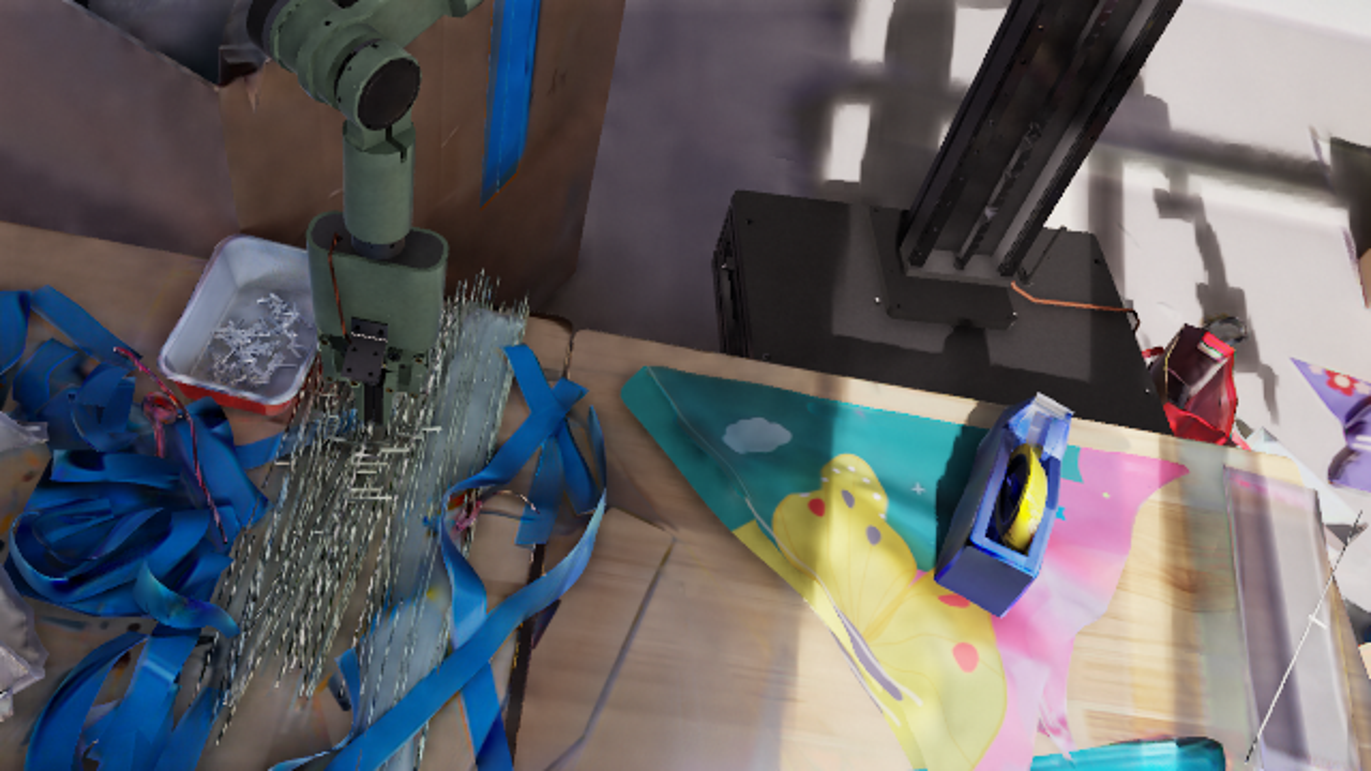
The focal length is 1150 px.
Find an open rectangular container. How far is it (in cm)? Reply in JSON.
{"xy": [258, 290], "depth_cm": 105.9}
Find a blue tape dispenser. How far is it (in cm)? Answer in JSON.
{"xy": [977, 555], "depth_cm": 94.0}
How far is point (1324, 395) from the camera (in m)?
2.074
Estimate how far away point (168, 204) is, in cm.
108.1
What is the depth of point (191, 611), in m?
0.824
